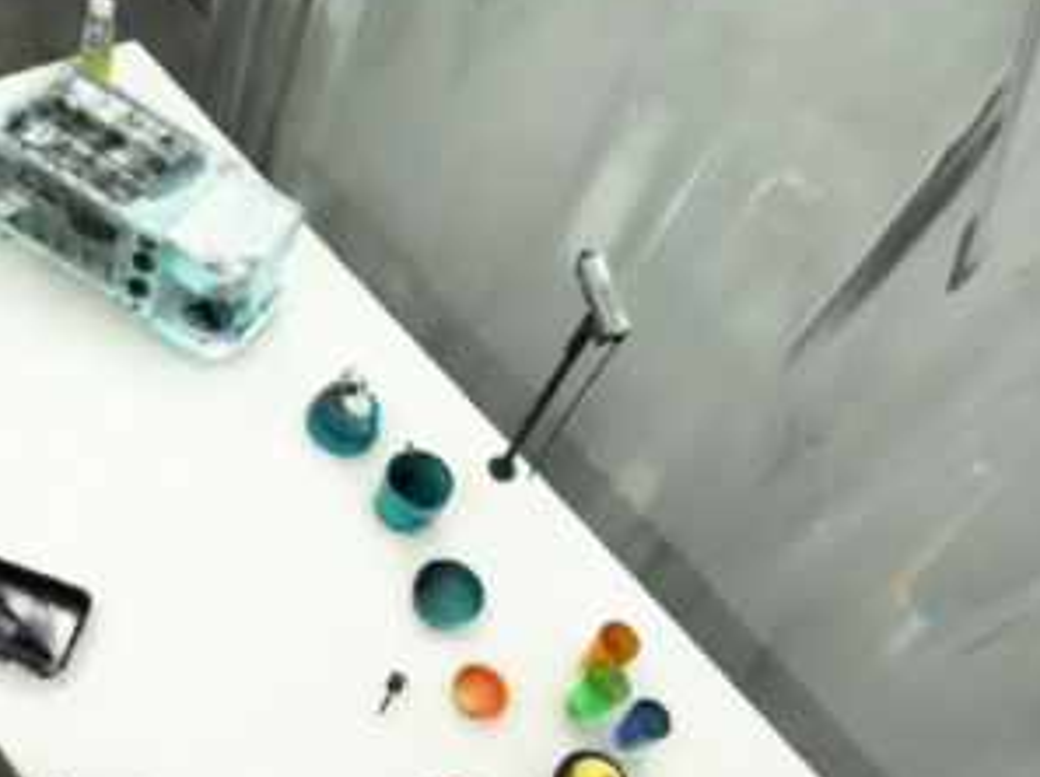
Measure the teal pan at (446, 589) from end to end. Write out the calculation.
True span: about 10.9 cm
Endpoints: (410, 595), (482, 595)
Span in the image = 482 - 410 = 72 px
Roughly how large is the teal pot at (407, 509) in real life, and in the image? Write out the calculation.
True span: about 12.9 cm
Endpoints: (391, 527), (433, 455)
Span in the image = sqrt((433 - 391)^2 + (527 - 455)^2) = 83 px
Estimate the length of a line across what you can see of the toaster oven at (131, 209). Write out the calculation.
True span: about 27.3 cm
Endpoints: (85, 282), (182, 129)
Span in the image = sqrt((182 - 85)^2 + (282 - 129)^2) = 181 px
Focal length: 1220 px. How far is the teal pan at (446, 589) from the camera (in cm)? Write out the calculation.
Distance from the camera = focal length * true span / span in the image = 1220 * 10.9 / 72 = 184.7 cm
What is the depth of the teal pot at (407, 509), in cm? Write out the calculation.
Distance from the camera = focal length * true span / span in the image = 1220 * 12.9 / 83 = 189.6 cm
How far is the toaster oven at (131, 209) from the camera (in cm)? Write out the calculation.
Distance from the camera = focal length * true span / span in the image = 1220 * 27.3 / 181 = 184.0 cm
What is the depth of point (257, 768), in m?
1.594
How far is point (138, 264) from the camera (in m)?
1.772
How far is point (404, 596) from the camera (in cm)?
179.0
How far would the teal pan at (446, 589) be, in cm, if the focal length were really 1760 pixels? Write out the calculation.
Distance from the camera = focal length * true span / span in the image = 1760 * 10.9 / 72 = 266.4 cm
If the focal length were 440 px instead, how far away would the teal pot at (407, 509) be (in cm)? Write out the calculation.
Distance from the camera = focal length * true span / span in the image = 440 * 12.9 / 83 = 68.4 cm
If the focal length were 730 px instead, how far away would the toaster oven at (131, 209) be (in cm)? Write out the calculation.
Distance from the camera = focal length * true span / span in the image = 730 * 27.3 / 181 = 110.1 cm
